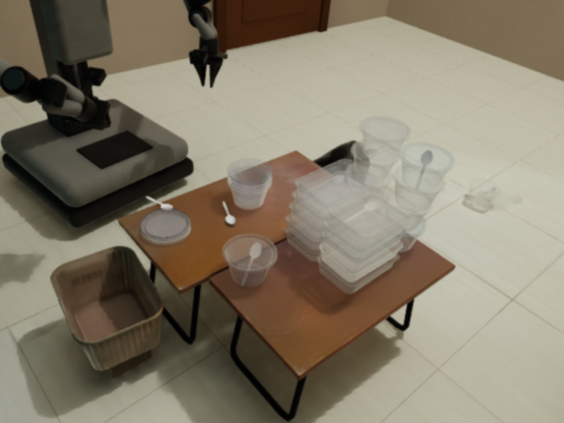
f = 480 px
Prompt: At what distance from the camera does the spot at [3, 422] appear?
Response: 107 centimeters

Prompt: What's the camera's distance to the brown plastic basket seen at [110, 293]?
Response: 128 centimeters

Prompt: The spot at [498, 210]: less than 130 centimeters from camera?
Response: No

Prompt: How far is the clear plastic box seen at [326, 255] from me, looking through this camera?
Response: 106 centimeters

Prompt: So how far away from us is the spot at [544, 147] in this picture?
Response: 227 centimeters

